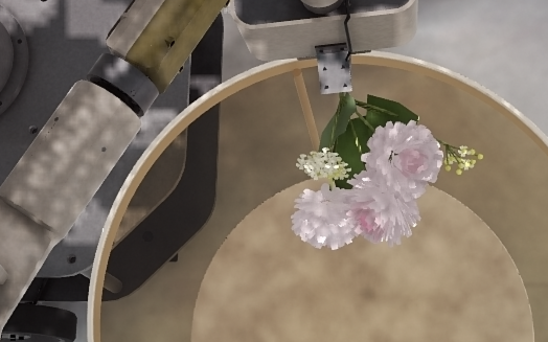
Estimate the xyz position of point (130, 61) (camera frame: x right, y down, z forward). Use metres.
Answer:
(-0.095, -0.073, 0.783)

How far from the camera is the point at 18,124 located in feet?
5.09

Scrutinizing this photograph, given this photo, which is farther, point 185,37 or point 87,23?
point 87,23

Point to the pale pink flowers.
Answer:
(369, 157)

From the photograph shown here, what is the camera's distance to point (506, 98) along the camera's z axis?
1852mm

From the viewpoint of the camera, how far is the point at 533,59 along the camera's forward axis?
186.2 cm

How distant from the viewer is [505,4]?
6.208 ft

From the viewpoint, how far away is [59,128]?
76.7 centimetres

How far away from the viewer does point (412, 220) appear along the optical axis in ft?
3.42

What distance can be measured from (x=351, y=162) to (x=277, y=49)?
0.15 metres

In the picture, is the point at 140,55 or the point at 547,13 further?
the point at 547,13

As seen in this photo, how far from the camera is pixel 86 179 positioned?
76.6cm

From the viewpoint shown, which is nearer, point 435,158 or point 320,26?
point 320,26

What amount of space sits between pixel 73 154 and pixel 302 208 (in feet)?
1.11

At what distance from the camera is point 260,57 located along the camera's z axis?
103.3 centimetres

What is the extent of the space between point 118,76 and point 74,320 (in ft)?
3.36

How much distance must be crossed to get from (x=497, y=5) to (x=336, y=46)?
0.95 meters

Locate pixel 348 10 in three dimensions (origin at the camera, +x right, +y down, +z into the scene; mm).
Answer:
(60, -128, 949)
